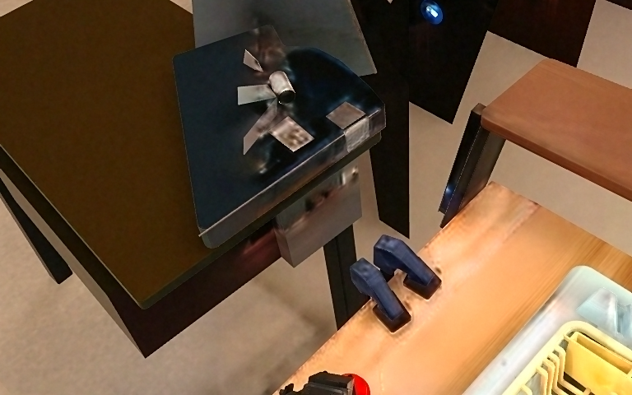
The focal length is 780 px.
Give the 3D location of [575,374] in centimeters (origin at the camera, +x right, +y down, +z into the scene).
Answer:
(22.1, 15.1, 66.6)

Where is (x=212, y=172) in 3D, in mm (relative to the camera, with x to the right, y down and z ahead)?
(-134, -33, 1015)

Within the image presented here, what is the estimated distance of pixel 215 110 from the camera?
1.09 meters

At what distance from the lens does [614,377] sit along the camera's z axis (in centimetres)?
63.4

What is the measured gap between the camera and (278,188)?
100.5 centimetres

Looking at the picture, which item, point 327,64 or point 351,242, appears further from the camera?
point 351,242

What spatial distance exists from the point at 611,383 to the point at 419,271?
221 millimetres

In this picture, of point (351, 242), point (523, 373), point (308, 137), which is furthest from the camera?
point (351, 242)

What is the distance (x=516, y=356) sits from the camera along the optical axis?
0.65 metres

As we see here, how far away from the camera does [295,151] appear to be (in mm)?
1024

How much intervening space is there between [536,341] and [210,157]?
52.6cm

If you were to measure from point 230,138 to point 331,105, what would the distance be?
0.14 meters

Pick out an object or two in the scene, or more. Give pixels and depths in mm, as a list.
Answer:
- paper (256, 94): 1103 mm
- clamp (398, 254): 789 mm
- roll (281, 91): 1067 mm
- flat angular strip (271, 113): 1073 mm
- dark blue case (322, 112): 1066 mm
- yellow dish rack (596, 367): 643 mm

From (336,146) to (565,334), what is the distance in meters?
0.46

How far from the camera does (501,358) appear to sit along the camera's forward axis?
653mm

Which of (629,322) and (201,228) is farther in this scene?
(201,228)

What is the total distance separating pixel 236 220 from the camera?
3.221ft

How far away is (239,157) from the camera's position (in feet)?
3.37
